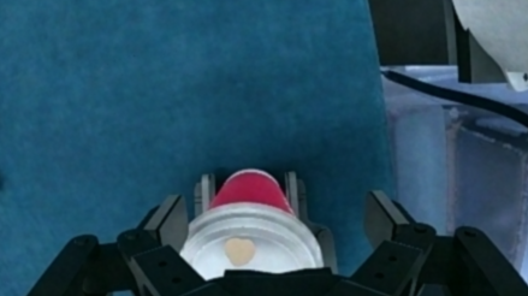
Right or left: which way to slide the gripper toward pixel (207, 70)? left
After going 50 mm forward, am I still short of pixel (207, 70)? True or false? true
